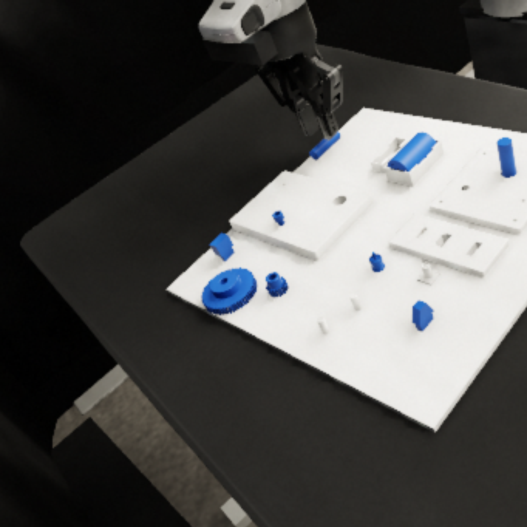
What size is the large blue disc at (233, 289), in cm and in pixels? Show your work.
Physical span ≈ 6.1 cm
Edge pixels: (204, 304), (254, 279)
Span in pixels = sqrt((254 - 204)^2 + (304 - 279)^2) = 56 px
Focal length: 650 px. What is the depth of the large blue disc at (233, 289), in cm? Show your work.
Depth = focal length * physical span / span in pixels = 650 * 6.1 / 56 = 70.8 cm
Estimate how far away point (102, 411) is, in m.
1.77
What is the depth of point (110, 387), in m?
1.81
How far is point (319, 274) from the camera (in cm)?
69.4
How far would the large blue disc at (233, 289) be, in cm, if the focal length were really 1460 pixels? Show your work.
Depth = focal length * physical span / span in pixels = 1460 * 6.1 / 56 = 159.0 cm
